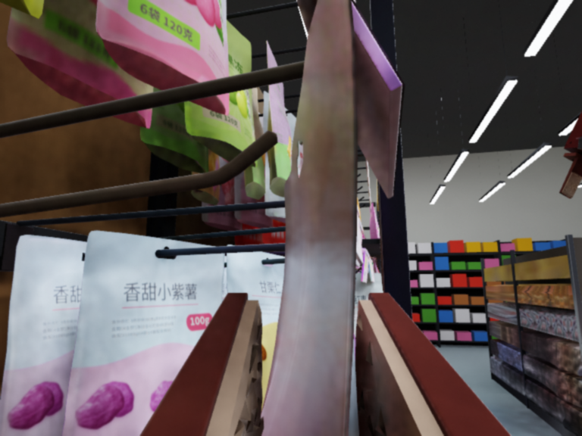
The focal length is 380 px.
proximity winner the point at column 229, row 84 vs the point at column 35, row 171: the point at column 229, row 84
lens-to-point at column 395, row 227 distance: 47.2 centimeters
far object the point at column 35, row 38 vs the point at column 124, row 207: the point at column 124, row 207
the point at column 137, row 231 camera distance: 52.5 centimeters
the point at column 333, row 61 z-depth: 6.1 centimeters
